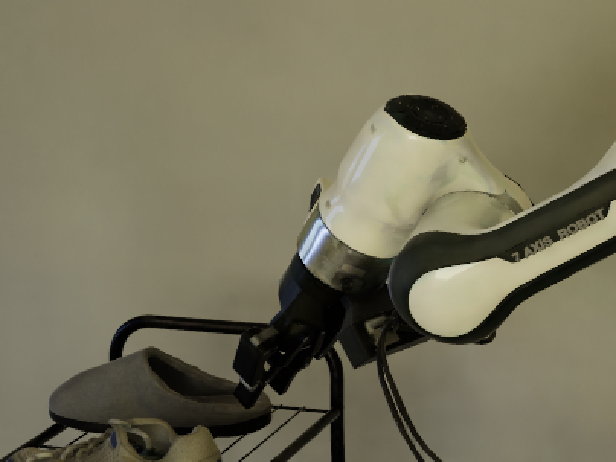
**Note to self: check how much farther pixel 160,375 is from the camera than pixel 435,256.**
0.63 m

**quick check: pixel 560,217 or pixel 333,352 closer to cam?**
Pixel 560,217

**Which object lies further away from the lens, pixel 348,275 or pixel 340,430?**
Pixel 340,430

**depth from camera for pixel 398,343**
1.57 m

